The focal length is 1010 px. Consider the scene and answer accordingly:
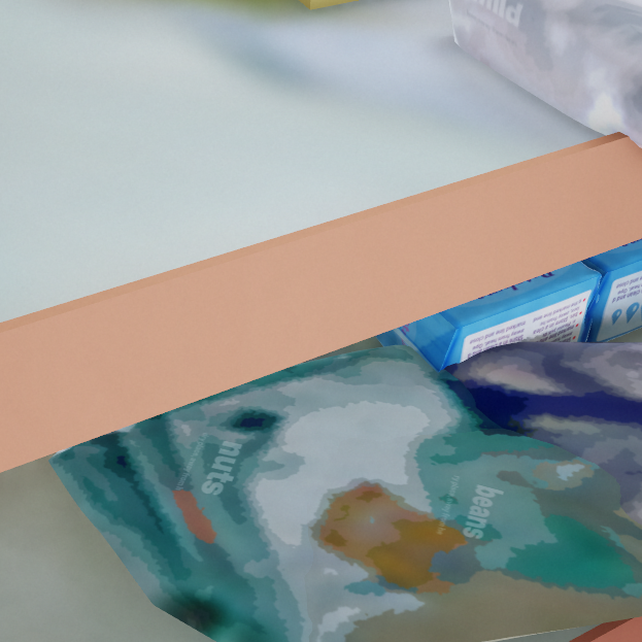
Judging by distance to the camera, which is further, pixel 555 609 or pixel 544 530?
pixel 544 530

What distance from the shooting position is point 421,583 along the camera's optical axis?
573mm

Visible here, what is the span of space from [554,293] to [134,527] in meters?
0.346

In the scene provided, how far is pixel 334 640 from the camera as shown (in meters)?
0.544

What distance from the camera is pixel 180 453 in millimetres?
644

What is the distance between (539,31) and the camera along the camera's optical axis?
0.387m

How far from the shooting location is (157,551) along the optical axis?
1.918 ft

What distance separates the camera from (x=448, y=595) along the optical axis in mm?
568

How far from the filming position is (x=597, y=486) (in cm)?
64.5

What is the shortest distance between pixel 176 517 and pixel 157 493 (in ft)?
0.077

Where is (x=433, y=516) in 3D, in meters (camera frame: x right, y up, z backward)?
(0.068, -0.119, -0.612)

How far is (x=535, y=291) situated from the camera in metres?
0.735

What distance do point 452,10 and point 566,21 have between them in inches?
2.77

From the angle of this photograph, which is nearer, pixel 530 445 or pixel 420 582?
pixel 420 582

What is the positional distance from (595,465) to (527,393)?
0.072m

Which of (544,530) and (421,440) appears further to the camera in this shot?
(421,440)

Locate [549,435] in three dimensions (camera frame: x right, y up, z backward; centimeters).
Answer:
(15.2, -7.7, -67.6)

